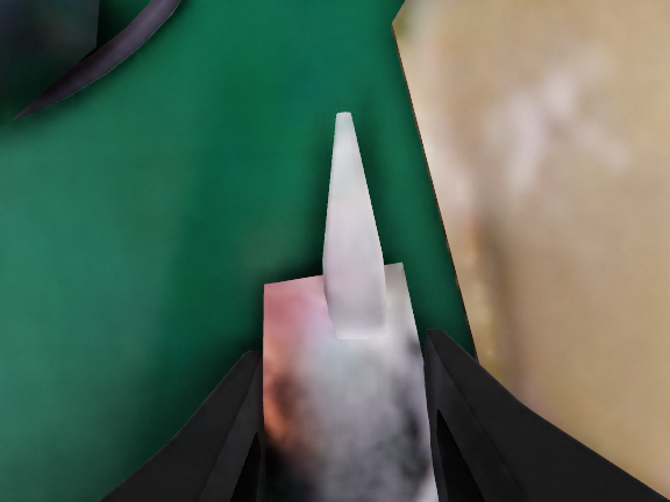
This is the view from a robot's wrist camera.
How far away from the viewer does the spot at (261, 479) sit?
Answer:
10.5 cm.
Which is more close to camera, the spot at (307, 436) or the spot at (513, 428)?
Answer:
The spot at (513, 428).
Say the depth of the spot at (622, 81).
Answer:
12.7 cm.
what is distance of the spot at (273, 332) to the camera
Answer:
11.0 cm.
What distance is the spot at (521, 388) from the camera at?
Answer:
12.1 cm.
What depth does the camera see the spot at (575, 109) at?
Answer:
12.5 cm.
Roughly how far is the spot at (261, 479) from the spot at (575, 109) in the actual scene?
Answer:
9.6 cm.
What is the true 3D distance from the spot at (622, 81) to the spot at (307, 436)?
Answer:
9.7 cm.
